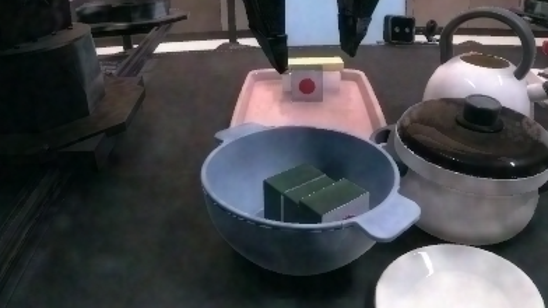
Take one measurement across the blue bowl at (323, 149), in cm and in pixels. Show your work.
True size ≈ 11.6 cm
Edges: (204, 194), (419, 208)
Size in the image = √((419 − 204)² + (208 − 194)²) = 215 px
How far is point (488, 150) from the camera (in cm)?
24.2
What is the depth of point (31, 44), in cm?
36.2
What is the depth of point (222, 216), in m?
0.24
